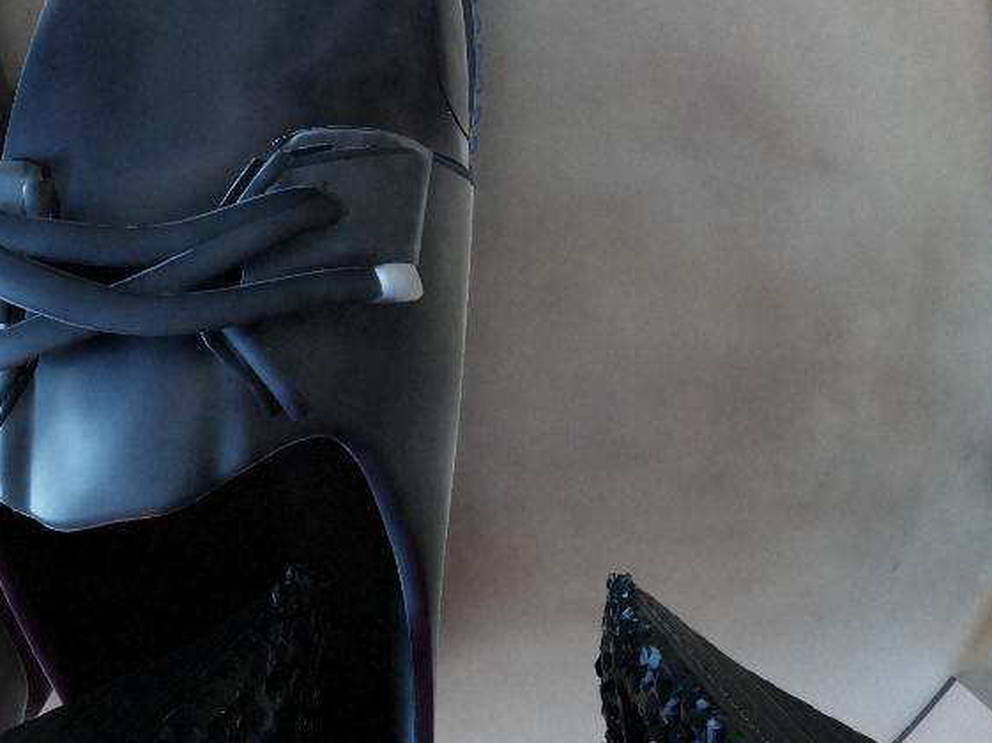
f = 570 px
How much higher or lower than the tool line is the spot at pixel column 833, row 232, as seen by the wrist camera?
60 mm up
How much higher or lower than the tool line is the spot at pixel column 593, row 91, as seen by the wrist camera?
93 mm up
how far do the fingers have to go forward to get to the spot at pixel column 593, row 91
86 mm
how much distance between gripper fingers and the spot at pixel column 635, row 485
95 mm
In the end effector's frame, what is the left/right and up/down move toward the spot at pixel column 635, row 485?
51 mm to the right, 23 mm down
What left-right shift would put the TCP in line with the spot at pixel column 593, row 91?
32 mm to the right
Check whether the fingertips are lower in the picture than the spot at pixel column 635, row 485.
yes
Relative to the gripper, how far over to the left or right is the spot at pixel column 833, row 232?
123 mm to the right
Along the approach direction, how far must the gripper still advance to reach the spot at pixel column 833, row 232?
103 mm
